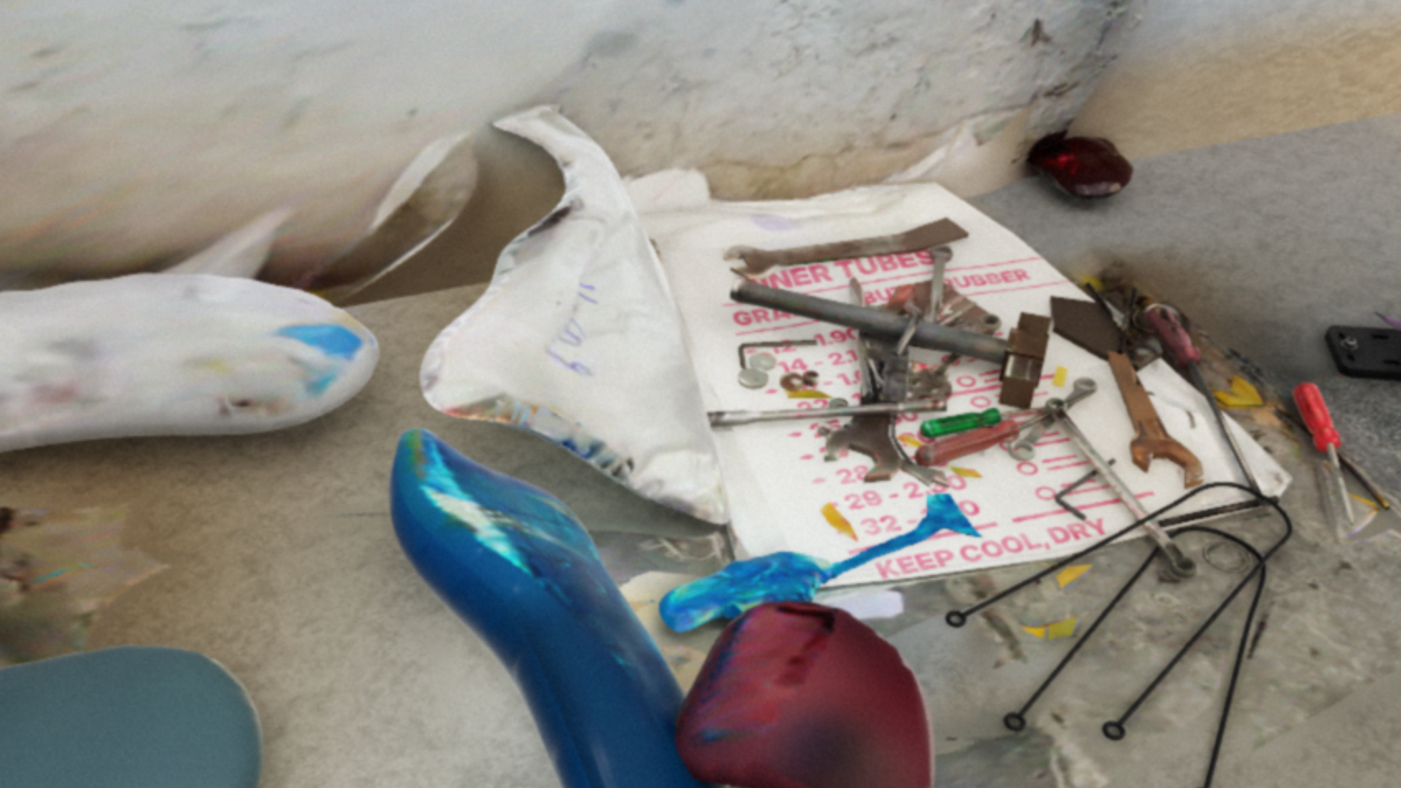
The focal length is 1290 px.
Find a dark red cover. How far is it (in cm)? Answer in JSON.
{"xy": [780, 679], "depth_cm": 82.3}
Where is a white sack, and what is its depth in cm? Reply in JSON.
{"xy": [574, 296], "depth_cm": 111.8}
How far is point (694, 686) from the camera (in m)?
0.846
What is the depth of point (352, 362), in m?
1.139
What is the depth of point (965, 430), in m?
1.161
